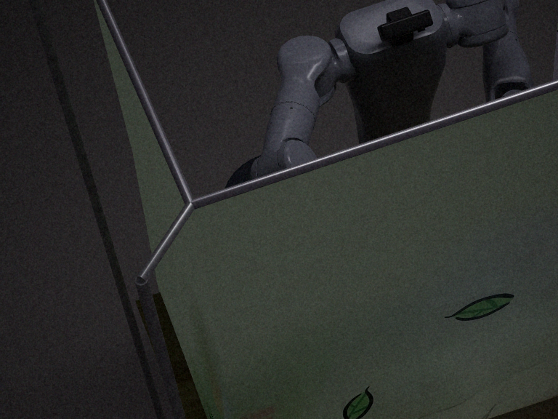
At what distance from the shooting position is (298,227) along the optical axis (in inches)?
96.11

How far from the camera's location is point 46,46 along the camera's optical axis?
2.751 meters

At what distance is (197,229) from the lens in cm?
234.7

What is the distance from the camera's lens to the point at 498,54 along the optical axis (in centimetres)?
337.6

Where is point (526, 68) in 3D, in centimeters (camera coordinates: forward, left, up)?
(336.2, -55.3, 31.6)

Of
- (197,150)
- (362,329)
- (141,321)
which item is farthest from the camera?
(197,150)

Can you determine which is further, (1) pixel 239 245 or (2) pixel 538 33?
(2) pixel 538 33

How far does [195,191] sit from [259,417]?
1.704 m

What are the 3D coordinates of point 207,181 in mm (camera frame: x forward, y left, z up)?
(4550, 216, 85)

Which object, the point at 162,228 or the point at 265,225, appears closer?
the point at 265,225

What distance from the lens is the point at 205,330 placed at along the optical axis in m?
2.851

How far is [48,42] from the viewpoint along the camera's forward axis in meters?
2.745

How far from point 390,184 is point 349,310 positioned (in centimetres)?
35.4

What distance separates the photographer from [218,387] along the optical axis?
2.906 meters

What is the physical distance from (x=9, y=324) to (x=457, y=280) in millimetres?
1916

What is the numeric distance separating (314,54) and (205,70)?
5.671 feet

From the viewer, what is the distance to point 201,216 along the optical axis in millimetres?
2323

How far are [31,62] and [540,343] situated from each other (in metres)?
2.384

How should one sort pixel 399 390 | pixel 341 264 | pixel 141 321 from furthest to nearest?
pixel 141 321, pixel 399 390, pixel 341 264

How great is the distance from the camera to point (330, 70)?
3.126 m

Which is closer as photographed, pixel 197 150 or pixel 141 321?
pixel 141 321

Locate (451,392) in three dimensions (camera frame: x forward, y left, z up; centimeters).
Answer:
(308.0, -35.3, -37.4)

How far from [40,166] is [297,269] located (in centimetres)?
223.8
